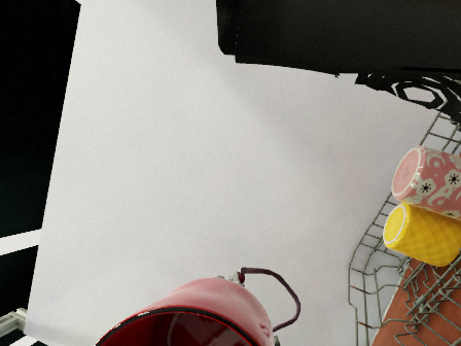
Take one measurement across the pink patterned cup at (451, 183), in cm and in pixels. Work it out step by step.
True size ~ 8.5 cm
Edge pixels: (441, 215), (460, 156)
Size in pixels = sqrt((460 - 441)**2 + (215 - 156)**2) = 62 px
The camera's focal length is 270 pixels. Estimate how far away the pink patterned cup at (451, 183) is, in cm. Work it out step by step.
Depth = focal length * true size / size in pixels = 270 * 8.5 / 62 = 37.0 cm
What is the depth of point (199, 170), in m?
0.666
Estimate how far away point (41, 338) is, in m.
0.830
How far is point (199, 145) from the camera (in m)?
0.657
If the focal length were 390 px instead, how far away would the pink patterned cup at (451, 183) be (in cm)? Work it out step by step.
Depth = focal length * true size / size in pixels = 390 * 8.5 / 62 = 53.5 cm
